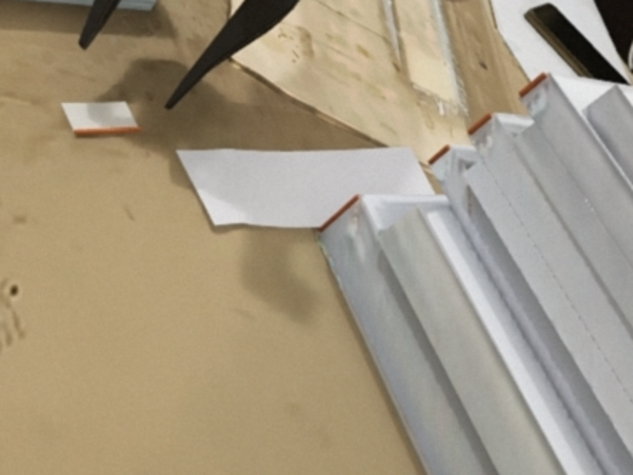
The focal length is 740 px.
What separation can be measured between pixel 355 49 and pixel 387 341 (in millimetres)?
266

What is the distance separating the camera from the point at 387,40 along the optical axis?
2.035ft

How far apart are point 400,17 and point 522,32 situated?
198mm

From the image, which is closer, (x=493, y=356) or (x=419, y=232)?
(x=493, y=356)

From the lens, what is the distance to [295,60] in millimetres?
518

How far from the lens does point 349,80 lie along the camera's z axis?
548 millimetres

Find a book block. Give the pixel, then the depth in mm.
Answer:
[629,381], 329 mm

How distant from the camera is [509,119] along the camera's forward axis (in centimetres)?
37.1

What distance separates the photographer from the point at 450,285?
0.365m

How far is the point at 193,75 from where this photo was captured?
1.162ft

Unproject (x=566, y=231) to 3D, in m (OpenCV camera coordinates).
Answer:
(0.104, -0.003, 0.344)

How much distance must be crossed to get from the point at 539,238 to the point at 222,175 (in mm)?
162

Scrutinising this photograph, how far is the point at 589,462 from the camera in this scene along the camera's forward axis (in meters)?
0.344

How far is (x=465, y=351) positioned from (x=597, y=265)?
2.67 inches

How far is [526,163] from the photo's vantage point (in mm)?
356

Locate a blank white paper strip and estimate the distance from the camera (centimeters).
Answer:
(255, 178), 42.4 centimeters

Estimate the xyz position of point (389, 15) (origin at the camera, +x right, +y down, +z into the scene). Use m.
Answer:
(0.058, -0.187, 0.650)

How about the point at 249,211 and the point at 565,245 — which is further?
the point at 249,211
